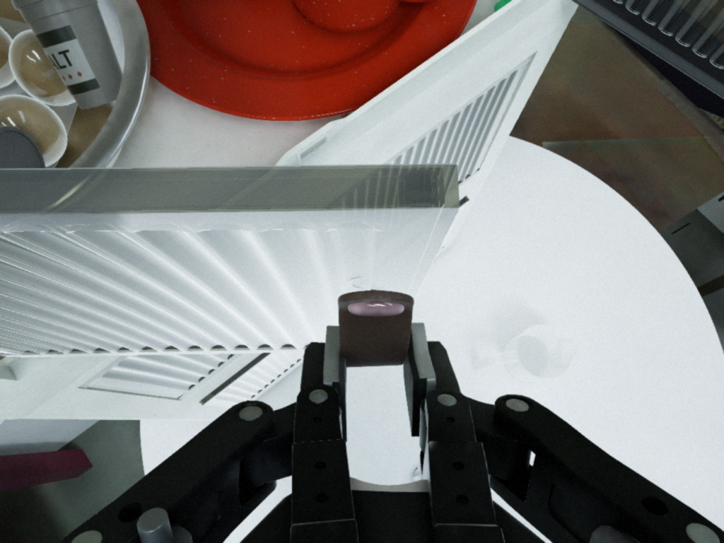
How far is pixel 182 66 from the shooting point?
34.6cm

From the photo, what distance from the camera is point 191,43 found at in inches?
14.14

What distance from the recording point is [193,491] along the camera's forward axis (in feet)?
0.385

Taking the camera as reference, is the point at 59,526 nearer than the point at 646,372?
No

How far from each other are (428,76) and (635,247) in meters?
0.720

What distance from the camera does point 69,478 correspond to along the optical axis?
145.4 cm

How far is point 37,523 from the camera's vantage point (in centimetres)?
147.1

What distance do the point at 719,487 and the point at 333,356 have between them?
2.917ft

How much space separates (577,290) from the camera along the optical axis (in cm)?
89.1

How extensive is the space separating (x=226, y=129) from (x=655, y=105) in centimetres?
121.1

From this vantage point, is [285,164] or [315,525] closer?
[315,525]

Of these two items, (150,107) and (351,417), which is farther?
(351,417)

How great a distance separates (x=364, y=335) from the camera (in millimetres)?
161

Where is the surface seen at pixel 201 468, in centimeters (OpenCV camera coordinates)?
(-3.6, 4.4, 12.2)

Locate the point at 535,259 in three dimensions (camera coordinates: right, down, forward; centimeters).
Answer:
(28.6, -1.9, 90.4)

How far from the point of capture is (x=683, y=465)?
0.819m

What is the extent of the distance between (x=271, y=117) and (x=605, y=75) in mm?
1243
